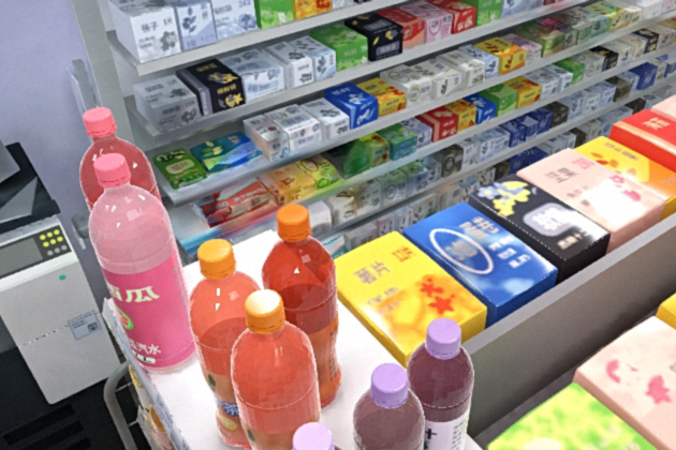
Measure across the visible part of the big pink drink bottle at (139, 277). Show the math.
Real size ≈ 8.0 cm
Edge pixels: (108, 288), (181, 264)
Size in pixels = √((181 - 108)² + (288 - 264)²) = 77 px
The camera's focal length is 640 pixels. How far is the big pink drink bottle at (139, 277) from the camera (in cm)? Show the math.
Distance from the camera = focal length · real size / size in pixels = 640 · 8.0 / 77 = 66.5 cm
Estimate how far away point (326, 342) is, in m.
0.663
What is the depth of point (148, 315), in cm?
70.5
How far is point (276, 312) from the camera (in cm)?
49.5
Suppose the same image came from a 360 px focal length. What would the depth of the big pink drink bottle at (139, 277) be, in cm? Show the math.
Distance from the camera = focal length · real size / size in pixels = 360 · 8.0 / 77 = 37.4 cm
